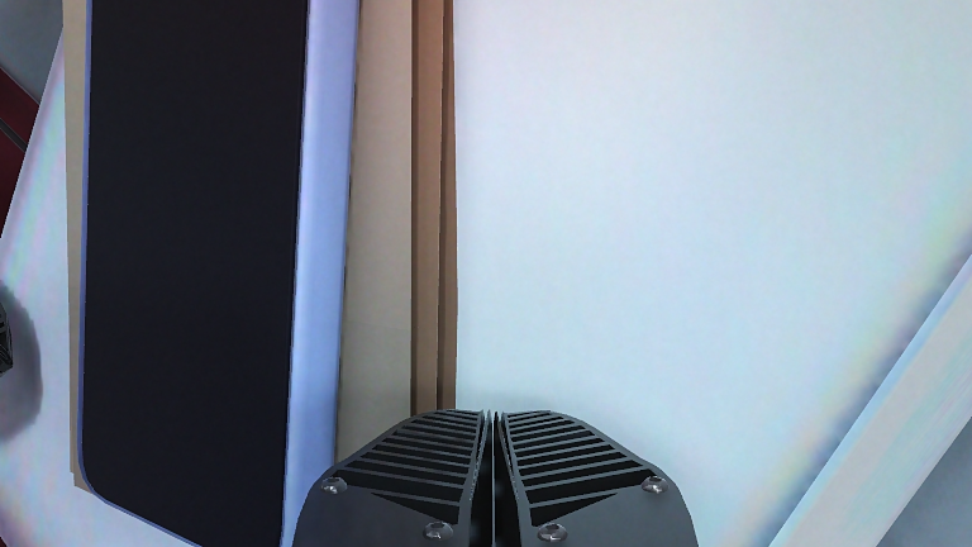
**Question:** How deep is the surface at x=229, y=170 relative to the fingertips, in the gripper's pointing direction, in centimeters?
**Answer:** 3.0

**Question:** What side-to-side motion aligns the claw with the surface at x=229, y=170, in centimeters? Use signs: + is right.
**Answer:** -5.2

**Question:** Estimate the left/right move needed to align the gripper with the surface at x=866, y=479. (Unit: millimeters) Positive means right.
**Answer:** 70

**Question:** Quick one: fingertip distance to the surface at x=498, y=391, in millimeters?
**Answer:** 17

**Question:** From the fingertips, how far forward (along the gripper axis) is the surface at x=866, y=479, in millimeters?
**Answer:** 7

